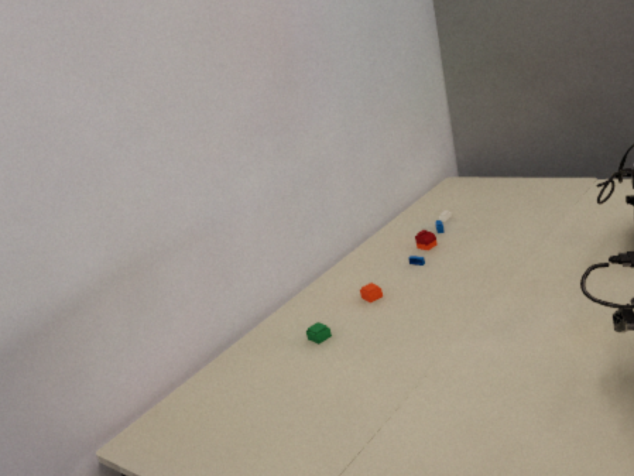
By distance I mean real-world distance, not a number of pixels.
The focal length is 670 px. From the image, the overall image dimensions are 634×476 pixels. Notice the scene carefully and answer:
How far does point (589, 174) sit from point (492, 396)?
1030 millimetres

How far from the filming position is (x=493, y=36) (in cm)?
173.9

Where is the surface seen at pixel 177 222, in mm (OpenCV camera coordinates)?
(-244, -27, 1163)

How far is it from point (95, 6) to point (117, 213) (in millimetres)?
321

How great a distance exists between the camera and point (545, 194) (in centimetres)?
160.5

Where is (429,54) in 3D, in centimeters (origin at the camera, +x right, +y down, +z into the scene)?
(28.7, -47.0, 175.9)

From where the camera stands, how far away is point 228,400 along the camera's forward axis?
3.614 ft

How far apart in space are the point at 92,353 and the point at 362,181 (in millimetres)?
766

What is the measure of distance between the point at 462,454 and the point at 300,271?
62.5 centimetres

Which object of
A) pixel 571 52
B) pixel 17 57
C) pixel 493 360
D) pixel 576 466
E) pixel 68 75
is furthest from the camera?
pixel 571 52

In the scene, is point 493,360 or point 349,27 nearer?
point 493,360

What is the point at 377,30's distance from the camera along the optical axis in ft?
5.176

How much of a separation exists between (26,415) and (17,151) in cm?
38.9

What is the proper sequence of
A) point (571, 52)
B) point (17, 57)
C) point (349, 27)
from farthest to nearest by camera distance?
1. point (571, 52)
2. point (349, 27)
3. point (17, 57)

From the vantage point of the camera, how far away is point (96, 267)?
1044 mm

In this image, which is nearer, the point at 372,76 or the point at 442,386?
the point at 442,386

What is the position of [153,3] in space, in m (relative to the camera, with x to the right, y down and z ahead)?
(-0.269, -0.384, 1.093)

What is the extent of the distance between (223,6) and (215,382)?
0.670 m

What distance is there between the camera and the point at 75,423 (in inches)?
40.67

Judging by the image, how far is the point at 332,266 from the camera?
59.46 inches

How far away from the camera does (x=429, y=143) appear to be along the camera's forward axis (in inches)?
70.52

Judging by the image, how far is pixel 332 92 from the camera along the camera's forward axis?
4.813 feet

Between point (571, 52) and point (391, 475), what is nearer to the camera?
point (391, 475)
